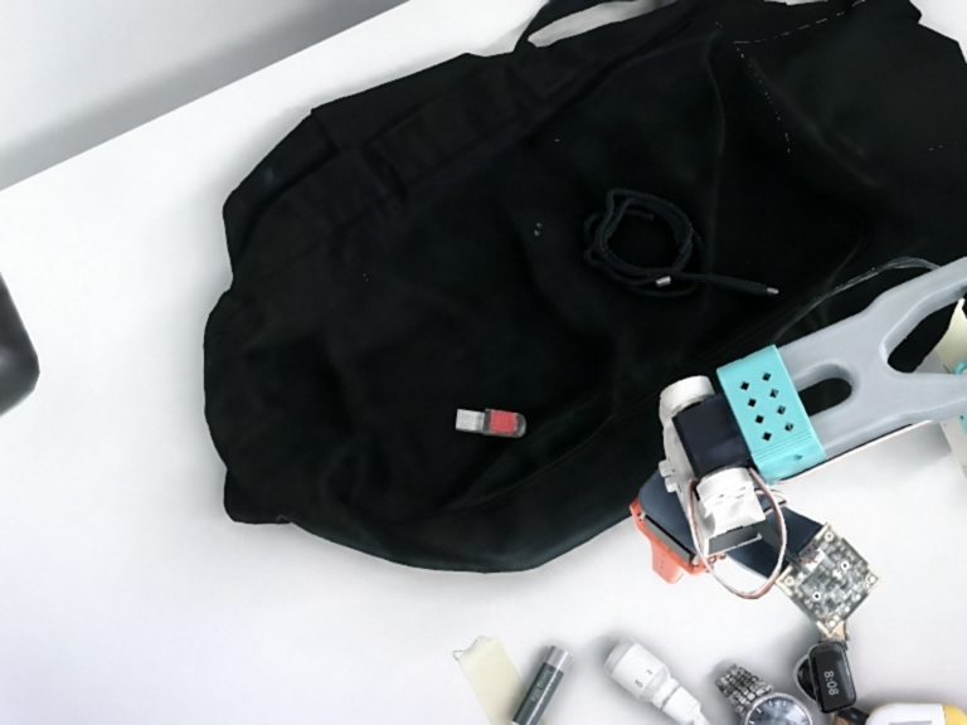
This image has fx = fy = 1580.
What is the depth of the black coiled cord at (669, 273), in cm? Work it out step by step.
Real size ≈ 4.8 cm
Edge pixels: (651, 298), (698, 235)
Size in the image = √((698 - 651)² + (298 - 235)²) = 79 px
Depth = focal length × real size / size in the image = 1580 × 4.8 / 79 = 96.0 cm
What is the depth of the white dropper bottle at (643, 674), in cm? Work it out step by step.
Real size ≈ 3.3 cm
Edge pixels: (613, 650), (661, 689)
Size in the image = √((661 - 613)² + (689 - 650)²) = 62 px
Depth = focal length × real size / size in the image = 1580 × 3.3 / 62 = 84.1 cm
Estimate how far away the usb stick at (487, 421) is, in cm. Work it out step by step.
Real size ≈ 4.1 cm
Edge pixels: (457, 419), (526, 425)
Size in the image = √((526 - 457)² + (425 - 419)²) = 69 px
Depth = focal length × real size / size in the image = 1580 × 4.1 / 69 = 93.9 cm
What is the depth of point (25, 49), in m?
1.242
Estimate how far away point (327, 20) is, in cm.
121.5
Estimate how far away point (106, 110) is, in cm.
121.3
